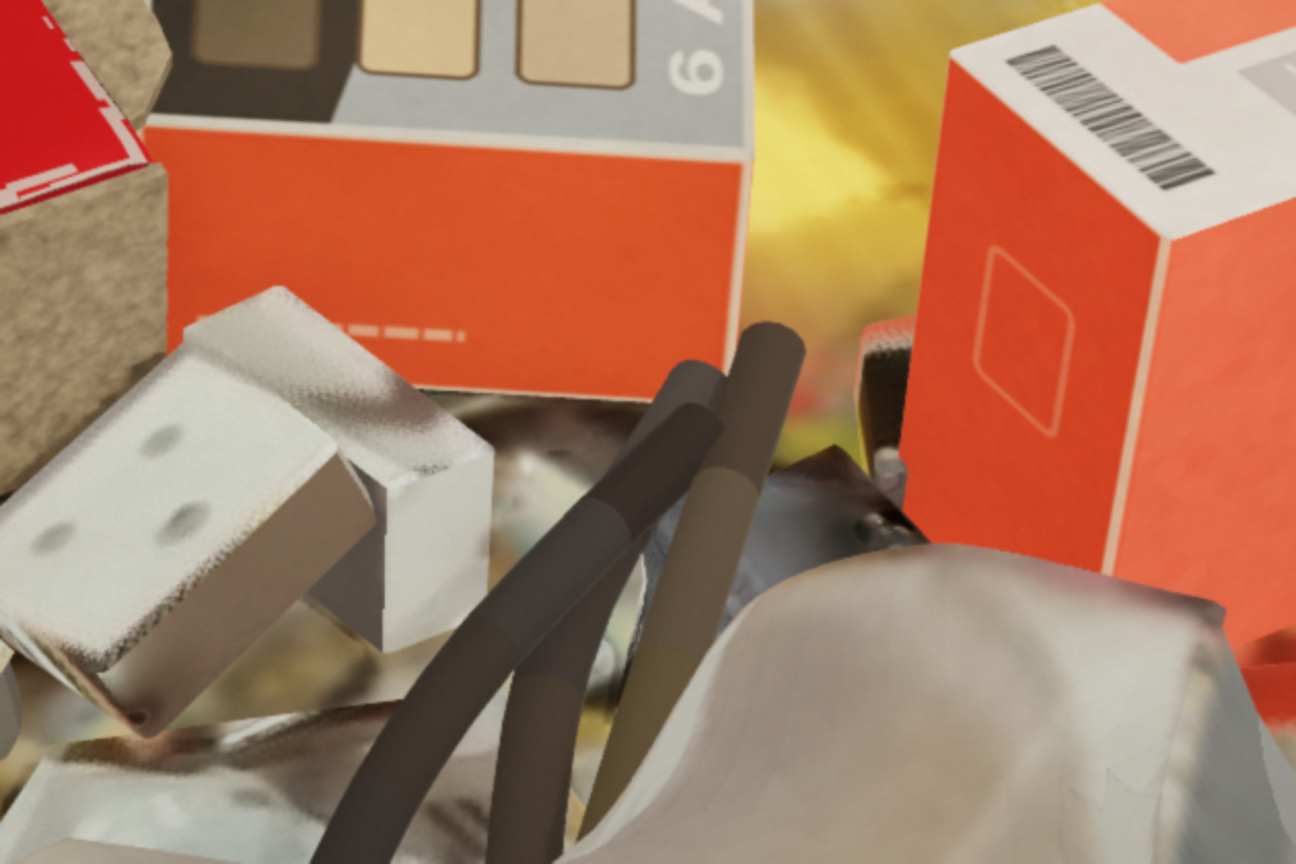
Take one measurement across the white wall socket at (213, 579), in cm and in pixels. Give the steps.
Physical size ≈ 6.1 cm
Edge pixels: (87, 699), (415, 388)
Apparent size = sqrt((415 - 87)^2 + (699 - 388)^2) = 452 px
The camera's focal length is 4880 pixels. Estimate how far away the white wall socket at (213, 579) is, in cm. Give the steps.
Depth = focal length * physical size / apparent size = 4880 * 6.1 / 452 = 65.9 cm
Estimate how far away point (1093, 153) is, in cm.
62.5
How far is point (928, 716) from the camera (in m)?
0.452
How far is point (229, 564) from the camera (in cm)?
63.9
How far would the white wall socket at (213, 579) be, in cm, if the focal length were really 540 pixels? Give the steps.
Depth = focal length * physical size / apparent size = 540 * 6.1 / 452 = 7.3 cm
